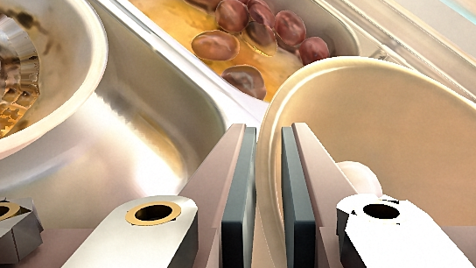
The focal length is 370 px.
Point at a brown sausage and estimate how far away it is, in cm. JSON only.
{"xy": [230, 16], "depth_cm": 47.4}
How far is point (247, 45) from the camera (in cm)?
49.0
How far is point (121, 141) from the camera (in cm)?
32.7
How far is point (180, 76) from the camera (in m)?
0.323
